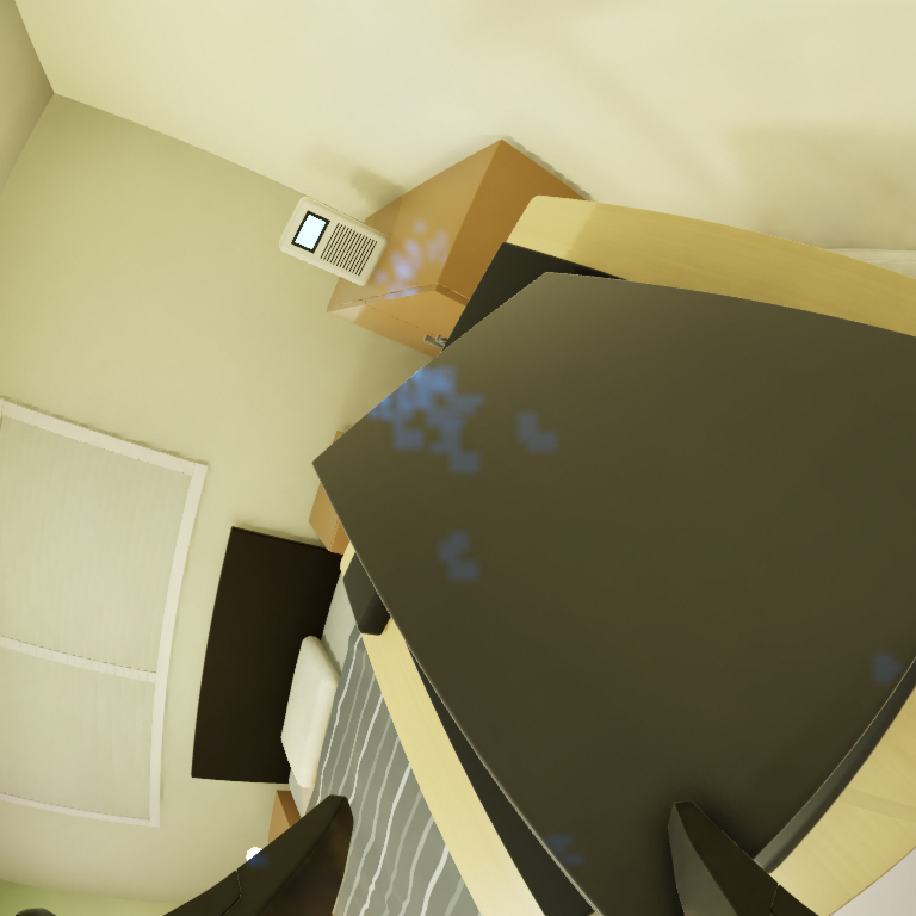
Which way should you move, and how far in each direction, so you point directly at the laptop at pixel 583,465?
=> Right by 1.0 inches; up by 2.3 inches.
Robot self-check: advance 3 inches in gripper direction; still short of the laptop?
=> Yes.
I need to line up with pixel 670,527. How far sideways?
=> Right by 2.0 inches.
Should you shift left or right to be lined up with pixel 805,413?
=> Right.
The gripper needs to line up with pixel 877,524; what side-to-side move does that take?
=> Right by 4.3 inches.
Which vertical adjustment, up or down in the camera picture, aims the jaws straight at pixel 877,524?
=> Up.
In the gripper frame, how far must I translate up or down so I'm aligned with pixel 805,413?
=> Up by 3.3 inches.
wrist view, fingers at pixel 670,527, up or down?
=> Up.
